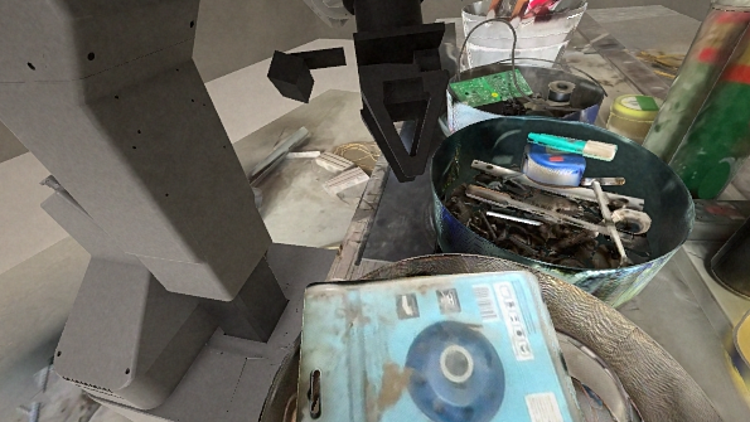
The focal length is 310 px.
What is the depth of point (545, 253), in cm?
38.7
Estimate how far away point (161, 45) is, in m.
0.397
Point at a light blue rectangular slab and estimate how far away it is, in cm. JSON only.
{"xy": [416, 398], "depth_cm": 22.9}
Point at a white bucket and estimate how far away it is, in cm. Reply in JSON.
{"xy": [546, 13], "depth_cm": 66.5}
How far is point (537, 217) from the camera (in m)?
0.433
